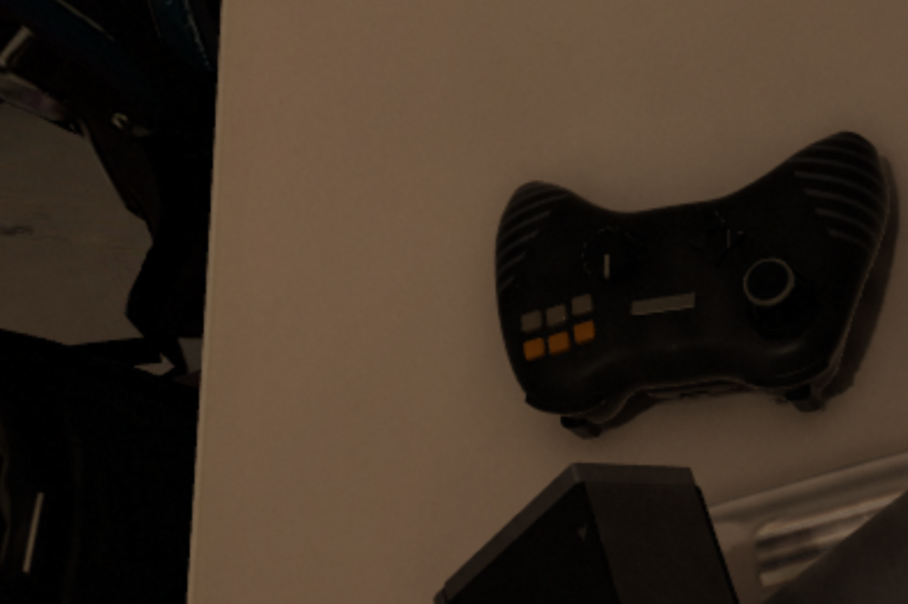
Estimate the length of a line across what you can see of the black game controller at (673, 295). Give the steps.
Real size: about 13.9 cm
Edges: (500, 323), (872, 264)
Size in the image = sqrt((872 - 500)^2 + (323 - 264)^2) = 377 px
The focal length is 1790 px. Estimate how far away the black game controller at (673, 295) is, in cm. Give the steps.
Distance from the camera = focal length * real size / size in the image = 1790 * 13.9 / 377 = 66.0 cm
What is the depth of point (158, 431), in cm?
97.5
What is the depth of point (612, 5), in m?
0.774
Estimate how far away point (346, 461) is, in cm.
69.7
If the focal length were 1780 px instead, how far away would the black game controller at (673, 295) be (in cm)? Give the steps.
Distance from the camera = focal length * real size / size in the image = 1780 * 13.9 / 377 = 65.6 cm
